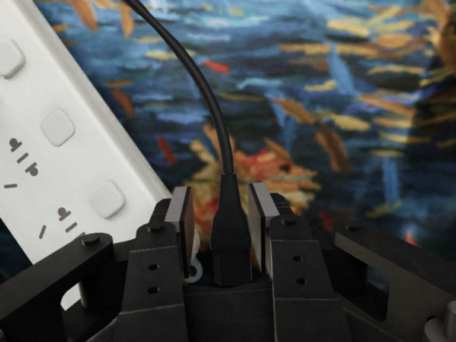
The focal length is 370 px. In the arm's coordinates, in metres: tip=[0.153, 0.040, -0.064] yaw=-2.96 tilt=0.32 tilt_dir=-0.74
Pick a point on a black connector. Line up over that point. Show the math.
Black connector: pixel (229, 241)
Spot straight below the gripper: (231, 201)
Gap right in the picture ≈ -0.002 m
Gap up in the picture ≈ -0.019 m
Picture right, in the arm's axes = (cos(yaw), sin(yaw)) = (cos(-2.96), sin(-2.96)) = (-0.984, -0.181)
Picture up, in the arm's axes = (-sin(yaw), cos(yaw)) = (0.181, -0.984)
Move = gap right × picture right + gap up × picture up = -0.002 × (-0.984, -0.181) + (-0.019) × (0.181, -0.984) = (-0.001, 0.019) m
Target = tip + move = (0.153, 0.040) + (-0.001, 0.019) = (0.152, 0.059) m
Distance to move = √((-0.001)² + 0.019²) = 0.019 m
Lined up already (within 0.02 m)? 0.019 < 0.02, so yes
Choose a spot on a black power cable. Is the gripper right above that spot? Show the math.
Black power cable: pixel (224, 136)
Spot straight below the gripper: (231, 201)
Gap right in the picture ≈ -0.003 m
Gap up in the picture ≈ 0.032 m
Picture right, in the arm's axes = (cos(yaw), sin(yaw)) = (cos(-2.96), sin(-2.96)) = (-0.984, -0.181)
Picture up, in the arm's axes = (-sin(yaw), cos(yaw)) = (0.181, -0.984)
Move = gap right × picture right + gap up × picture up = -0.003 × (-0.984, -0.181) + 0.032 × (0.181, -0.984) = (0.009, -0.031) m
Target = tip + move = (0.153, 0.040) + (0.009, -0.031) = (0.162, 0.009) m
Distance to move = √(0.009² + (-0.031)²) = 0.032 m
Lined up (within 0.02 m)? 0.032 ≥ 0.02, so no
